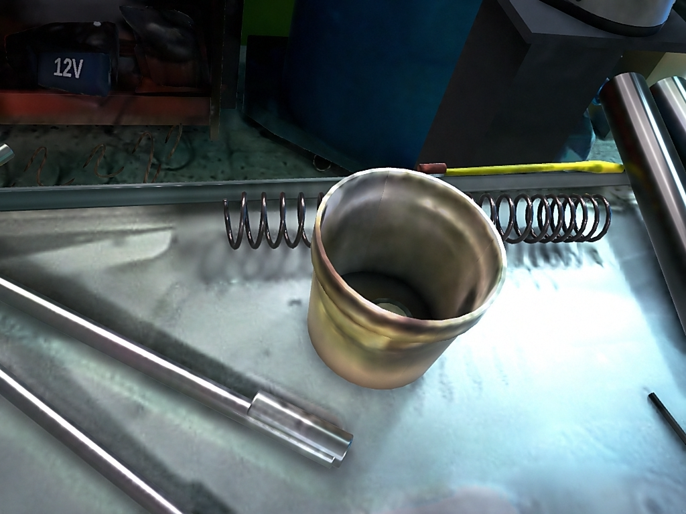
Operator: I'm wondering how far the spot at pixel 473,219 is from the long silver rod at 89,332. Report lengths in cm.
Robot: 19.8 centimeters
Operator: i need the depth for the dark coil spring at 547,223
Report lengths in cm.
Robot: 37.6 centimeters
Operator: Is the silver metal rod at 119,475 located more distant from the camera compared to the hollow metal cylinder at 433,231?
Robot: no
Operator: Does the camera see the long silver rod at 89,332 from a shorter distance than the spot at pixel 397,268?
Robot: yes
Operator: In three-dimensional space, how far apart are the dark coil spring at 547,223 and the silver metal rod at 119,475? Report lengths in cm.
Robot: 28.6 centimeters
